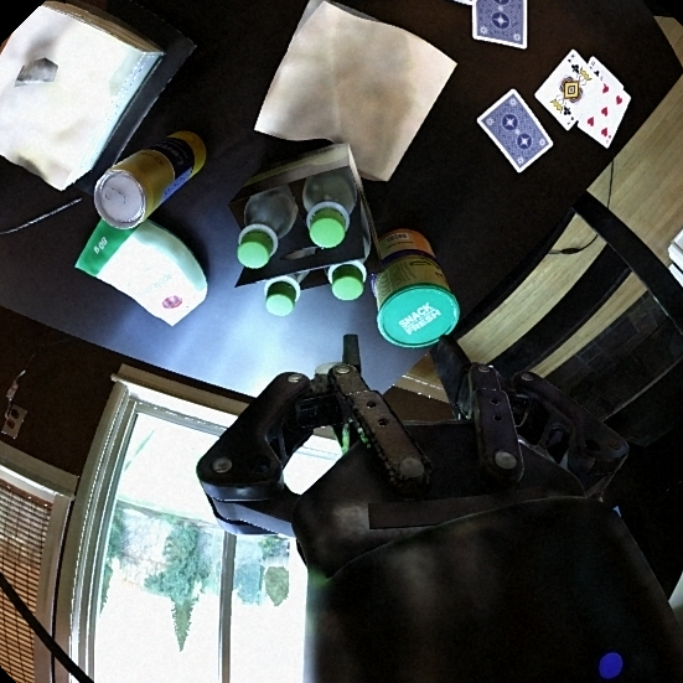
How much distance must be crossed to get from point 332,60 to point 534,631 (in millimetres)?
367

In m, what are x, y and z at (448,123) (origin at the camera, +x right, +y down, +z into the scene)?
(0.114, -0.241, 0.285)

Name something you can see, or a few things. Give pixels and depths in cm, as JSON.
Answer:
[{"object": "beige paper napkin", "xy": [336, 46], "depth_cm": 21.5}, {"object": "snack bag", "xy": [149, 254], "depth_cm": 36.8}, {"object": "chair", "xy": [615, 260], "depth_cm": 29.9}]

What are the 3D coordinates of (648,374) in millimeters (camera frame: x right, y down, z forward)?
(360, 34, 254)

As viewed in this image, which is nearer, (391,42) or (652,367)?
(391,42)

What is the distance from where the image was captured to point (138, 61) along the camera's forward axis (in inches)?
6.48

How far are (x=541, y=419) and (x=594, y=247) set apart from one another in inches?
62.39

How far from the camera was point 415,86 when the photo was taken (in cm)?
25.2

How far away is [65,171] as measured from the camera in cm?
21.3

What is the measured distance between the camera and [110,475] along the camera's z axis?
33.74 inches

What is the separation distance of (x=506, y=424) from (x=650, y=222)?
5.992 ft

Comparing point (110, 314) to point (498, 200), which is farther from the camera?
point (110, 314)

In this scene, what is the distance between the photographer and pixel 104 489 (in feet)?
2.675

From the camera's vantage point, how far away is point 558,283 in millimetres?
1318

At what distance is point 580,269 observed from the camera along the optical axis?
1.246m

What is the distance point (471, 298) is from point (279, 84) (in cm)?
39.2

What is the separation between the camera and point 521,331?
1570 millimetres

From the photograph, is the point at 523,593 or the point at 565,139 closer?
the point at 523,593
